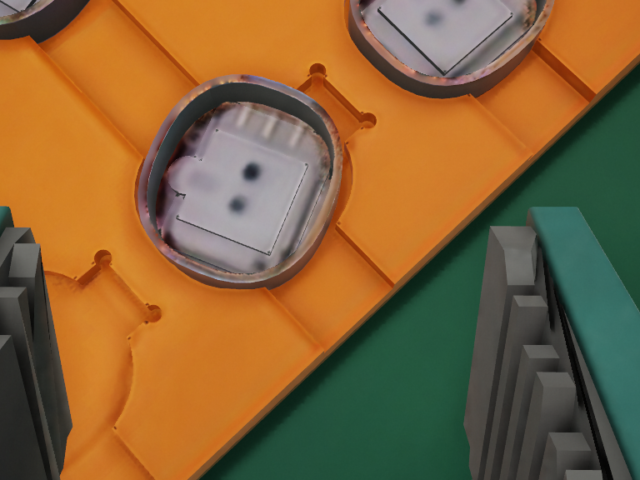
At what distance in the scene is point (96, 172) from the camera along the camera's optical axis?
0.123m

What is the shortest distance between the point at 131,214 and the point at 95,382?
0.91 inches

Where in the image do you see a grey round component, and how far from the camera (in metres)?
[231, 197], 0.122 metres

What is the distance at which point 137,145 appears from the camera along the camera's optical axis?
0.127 m

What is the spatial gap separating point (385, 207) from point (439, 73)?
0.072 feet

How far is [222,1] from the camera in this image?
130 millimetres

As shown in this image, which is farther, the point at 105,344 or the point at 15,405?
the point at 105,344

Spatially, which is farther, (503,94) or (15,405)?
(503,94)

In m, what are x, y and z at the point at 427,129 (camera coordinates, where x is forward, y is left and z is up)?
(0.125, -0.015, 0.016)

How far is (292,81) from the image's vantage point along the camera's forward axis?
0.127m

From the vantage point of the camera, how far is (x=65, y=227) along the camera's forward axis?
0.397 feet

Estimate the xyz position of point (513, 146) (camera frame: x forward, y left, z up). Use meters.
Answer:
(0.125, -0.027, 0.013)

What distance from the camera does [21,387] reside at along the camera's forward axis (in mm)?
64

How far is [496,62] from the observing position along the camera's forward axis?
4.83 inches

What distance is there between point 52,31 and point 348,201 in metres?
0.051

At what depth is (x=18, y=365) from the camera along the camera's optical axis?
6.3 centimetres
